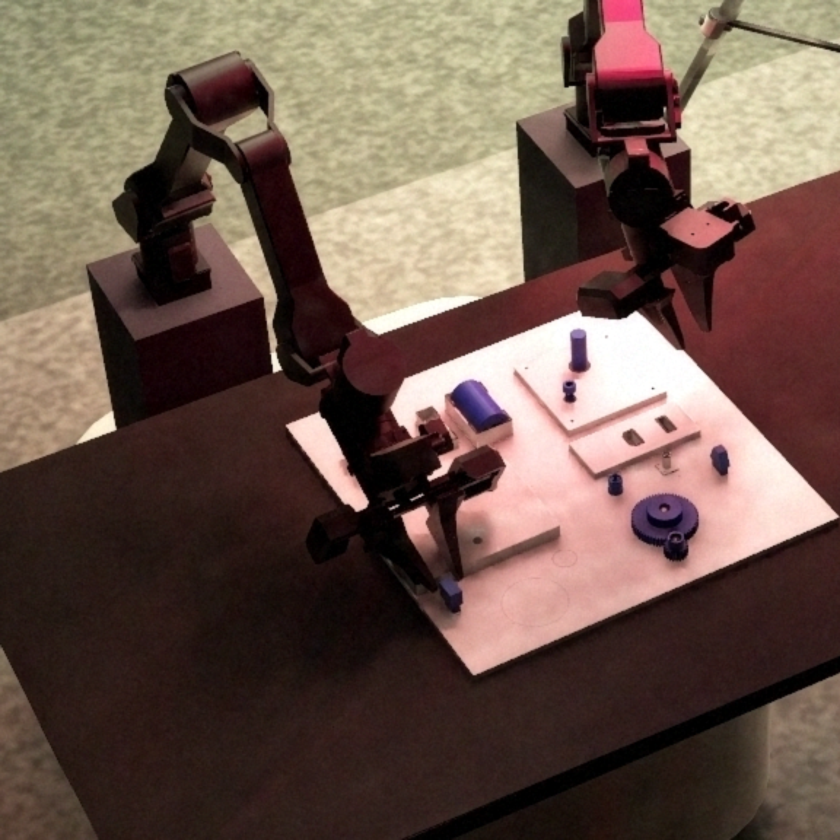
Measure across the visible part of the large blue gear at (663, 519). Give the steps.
Real size ≈ 6.1 cm
Opposite edges: (631, 519), (698, 519)
Size in pixels = 698 - 631 = 67 px
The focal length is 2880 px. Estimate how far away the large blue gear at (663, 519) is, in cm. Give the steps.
Depth = focal length * real size / size in pixels = 2880 * 6.1 / 67 = 262.2 cm
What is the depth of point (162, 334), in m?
2.90
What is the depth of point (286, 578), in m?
2.62
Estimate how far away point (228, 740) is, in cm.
248.0
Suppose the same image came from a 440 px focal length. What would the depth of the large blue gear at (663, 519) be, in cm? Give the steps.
Depth = focal length * real size / size in pixels = 440 * 6.1 / 67 = 40.1 cm
